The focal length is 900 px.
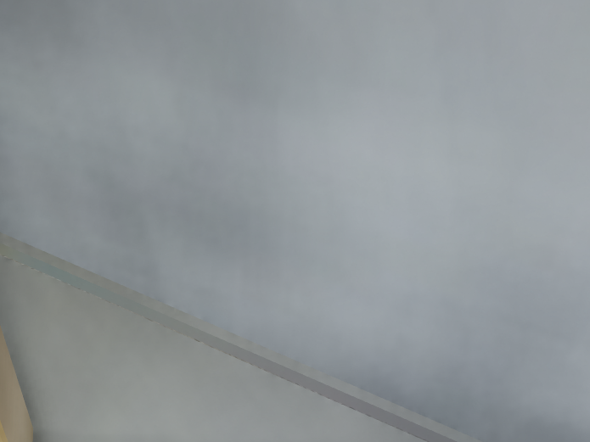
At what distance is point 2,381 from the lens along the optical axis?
17.4 centimetres

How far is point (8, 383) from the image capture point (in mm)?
181

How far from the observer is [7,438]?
0.573 ft

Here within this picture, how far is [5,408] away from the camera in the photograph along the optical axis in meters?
0.175

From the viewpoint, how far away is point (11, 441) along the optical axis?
7.03 inches
